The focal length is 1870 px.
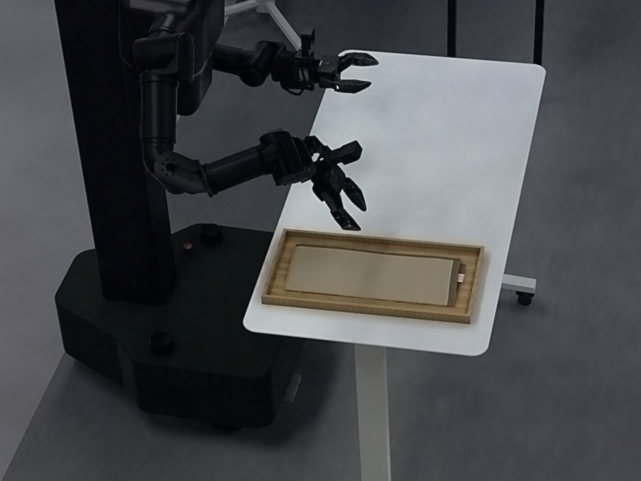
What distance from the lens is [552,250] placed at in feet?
19.27

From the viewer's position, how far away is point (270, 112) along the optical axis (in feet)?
21.29

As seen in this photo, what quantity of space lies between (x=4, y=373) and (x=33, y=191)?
34.05 inches

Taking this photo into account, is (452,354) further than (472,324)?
Yes

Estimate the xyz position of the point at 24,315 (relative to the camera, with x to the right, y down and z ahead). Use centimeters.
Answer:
(-90.8, 23.0, 573.2)

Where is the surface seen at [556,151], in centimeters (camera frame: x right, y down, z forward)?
(78.9, -29.6, 626.1)

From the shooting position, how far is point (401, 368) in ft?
18.02

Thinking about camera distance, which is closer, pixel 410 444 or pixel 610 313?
pixel 410 444

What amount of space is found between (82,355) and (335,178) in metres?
1.21

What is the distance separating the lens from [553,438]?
17.241 feet

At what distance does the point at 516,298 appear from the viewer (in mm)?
5708

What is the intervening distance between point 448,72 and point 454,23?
1123 mm

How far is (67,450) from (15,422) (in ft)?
0.66

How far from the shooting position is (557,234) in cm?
593.2

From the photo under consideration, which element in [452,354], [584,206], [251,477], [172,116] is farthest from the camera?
[584,206]

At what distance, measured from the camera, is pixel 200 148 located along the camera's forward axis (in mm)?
6346

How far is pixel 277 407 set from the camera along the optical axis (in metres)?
5.19
